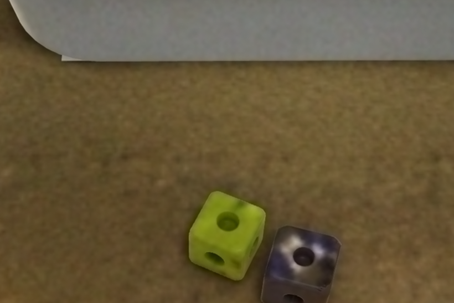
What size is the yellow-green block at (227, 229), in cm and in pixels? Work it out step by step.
Real size: about 4.4 cm
Opposite edges: (211, 270), (240, 200)
Apparent size = sqrt((240 - 211)^2 + (270 - 200)^2) = 76 px
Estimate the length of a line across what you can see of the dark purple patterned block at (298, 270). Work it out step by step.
Real size: about 3.5 cm
Opposite edges: (267, 263), (333, 279)
Apparent size = sqrt((333 - 267)^2 + (279 - 263)^2) = 68 px
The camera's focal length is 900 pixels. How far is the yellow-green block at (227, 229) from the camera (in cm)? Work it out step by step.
Distance from the camera = focal length * real size / apparent size = 900 * 4.4 / 76 = 52.1 cm
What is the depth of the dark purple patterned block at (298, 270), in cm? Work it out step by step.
Distance from the camera = focal length * real size / apparent size = 900 * 3.5 / 68 = 46.3 cm
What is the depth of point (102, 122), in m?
0.57
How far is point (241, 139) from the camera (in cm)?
56.1
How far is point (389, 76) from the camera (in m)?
0.59
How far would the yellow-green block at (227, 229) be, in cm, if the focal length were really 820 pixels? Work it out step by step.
Distance from the camera = focal length * real size / apparent size = 820 * 4.4 / 76 = 47.5 cm
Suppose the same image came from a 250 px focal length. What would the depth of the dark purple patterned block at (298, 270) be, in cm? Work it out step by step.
Distance from the camera = focal length * real size / apparent size = 250 * 3.5 / 68 = 12.9 cm
